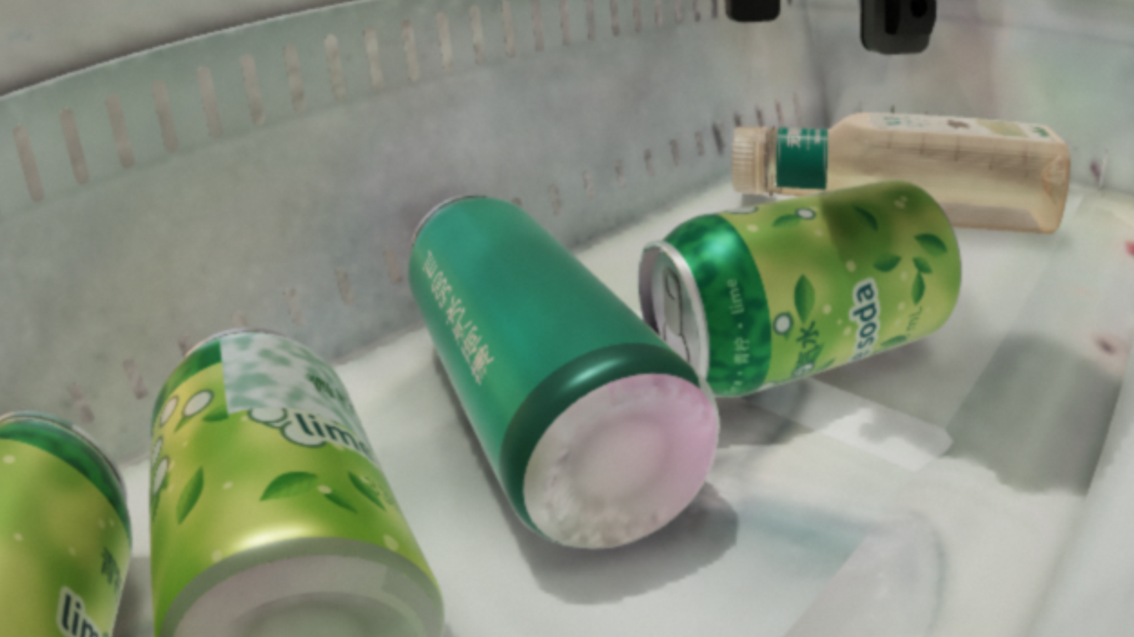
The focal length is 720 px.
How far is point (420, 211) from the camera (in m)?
0.325
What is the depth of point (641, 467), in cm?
19.1
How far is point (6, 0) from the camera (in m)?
0.189
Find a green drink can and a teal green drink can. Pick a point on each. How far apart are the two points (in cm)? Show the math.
Green drink can: at (879, 296), depth: about 23.3 cm
Teal green drink can: at (617, 398), depth: about 16.9 cm
Gap across the image: about 9.4 cm
Depth gap = 23.3 - 16.9 = 6.4 cm
Total distance = sqrt(gap across the image^2 + depth gap^2) = sqrt(9.4^2 + 6.4^2) = 11.4 cm
